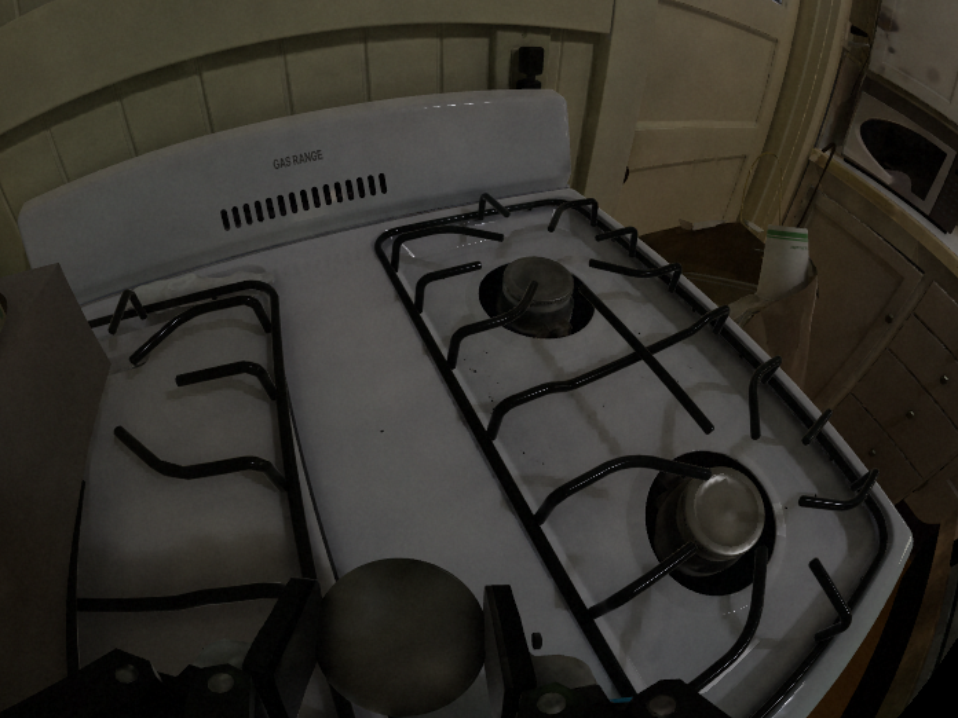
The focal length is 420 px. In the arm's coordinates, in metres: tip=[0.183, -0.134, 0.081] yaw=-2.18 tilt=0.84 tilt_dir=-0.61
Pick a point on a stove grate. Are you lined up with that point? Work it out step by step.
Stove grate: at (593, 633)
Where the gripper would land, going straight down: (405, 613)
Offset right in the image ≈ 0.081 m
Offset up in the image ≈ -0.008 m
Image right, in the arm's axes = (cos(yaw), sin(yaw)) = (cos(-2.18), sin(-2.18)) = (-0.572, -0.820)
Image up, in the arm's axes = (-sin(yaw), cos(yaw)) = (0.820, -0.572)
Move = offset right * image right + offset up * image up = 0.081 * (-0.572, -0.820) + (-0.008) * (0.820, -0.572) = (-0.053, -0.062) m
Target = tip + move = (0.183, -0.134) + (-0.053, -0.062) = (0.130, -0.196) m
Distance to move = sqrt((-0.053)^2 + (-0.062)^2) = 0.082 m
Lined up (within 0.02 m)? 0.082 >= 0.02, so no
